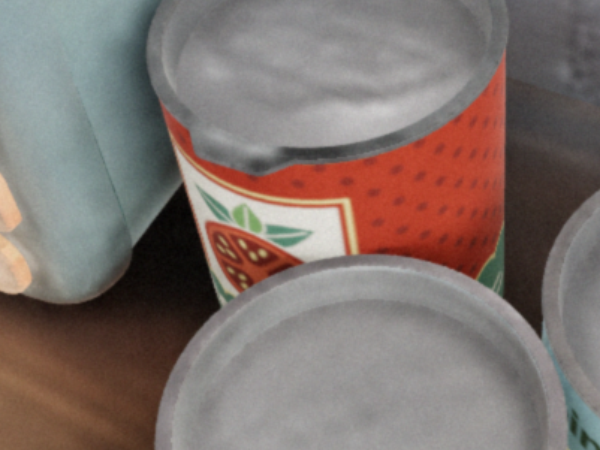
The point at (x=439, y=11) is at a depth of 22 centimetres.
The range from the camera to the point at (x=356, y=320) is 21 centimetres.
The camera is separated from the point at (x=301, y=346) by 21 centimetres.
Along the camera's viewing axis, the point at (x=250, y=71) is 22 centimetres out.
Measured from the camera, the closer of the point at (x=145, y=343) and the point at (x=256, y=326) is the point at (x=256, y=326).
